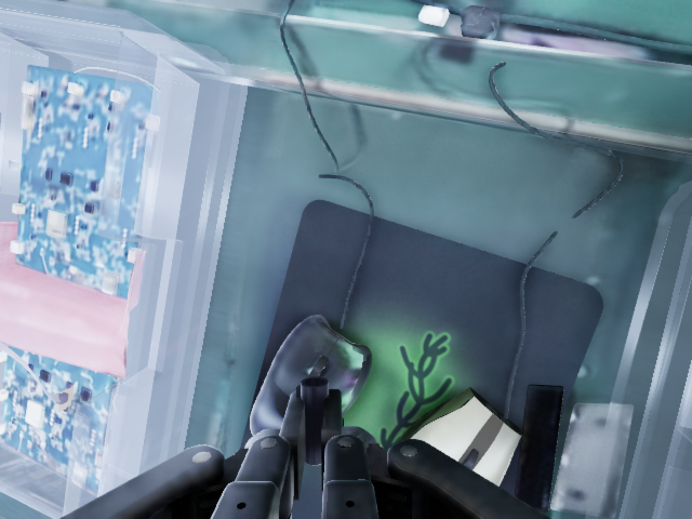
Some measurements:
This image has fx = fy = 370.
> Which of these is closer to the viewer: the thin black cable at (x=491, y=81) or the pink foam strip at (x=40, y=323)?
The thin black cable.
> I'd like the distance from the camera to point (x=337, y=275). (Unit: meters)
0.267 m.
> Which of point (x=84, y=196) and point (x=370, y=514) is at the greater distance from the camera?
Point (x=84, y=196).
> distance point (x=337, y=275) and the thin black cable at (x=491, y=81)
(Unit: meters)
0.153 m.
> Is the gap between the camera and point (x=427, y=248) smaller than 0.6 m?
Yes.
